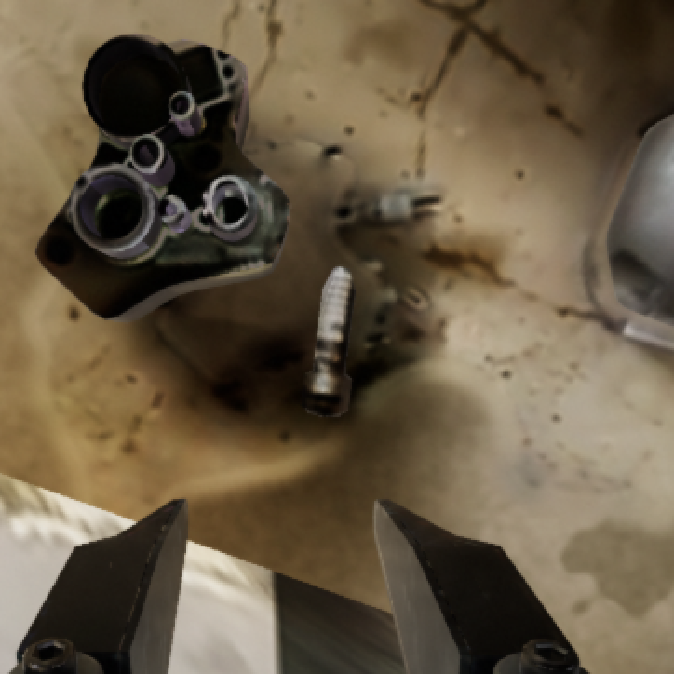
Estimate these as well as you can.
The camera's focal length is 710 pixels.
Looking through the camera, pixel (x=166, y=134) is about 0.241m away.
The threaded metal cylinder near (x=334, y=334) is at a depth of 0.261m.
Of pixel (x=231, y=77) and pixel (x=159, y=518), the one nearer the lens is pixel (x=159, y=518).
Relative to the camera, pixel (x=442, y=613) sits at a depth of 0.083m.
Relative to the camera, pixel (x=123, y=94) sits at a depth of 0.248m.
